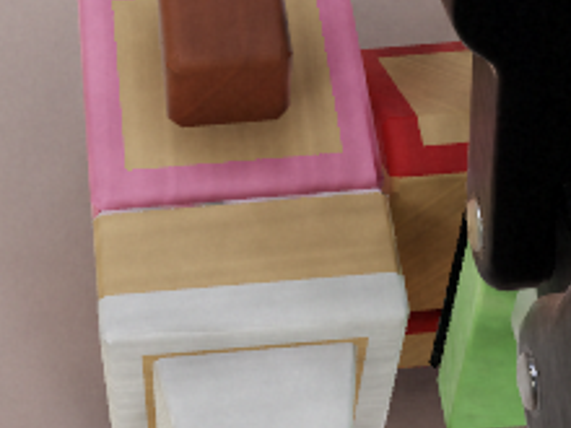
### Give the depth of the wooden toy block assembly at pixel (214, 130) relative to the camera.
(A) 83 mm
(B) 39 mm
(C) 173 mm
(C)

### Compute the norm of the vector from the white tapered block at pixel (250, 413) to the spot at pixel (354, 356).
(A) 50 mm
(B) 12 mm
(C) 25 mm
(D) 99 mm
(B)

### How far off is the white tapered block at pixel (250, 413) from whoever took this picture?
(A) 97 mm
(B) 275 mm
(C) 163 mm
(C)

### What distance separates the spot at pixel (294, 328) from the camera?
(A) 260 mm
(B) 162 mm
(B)

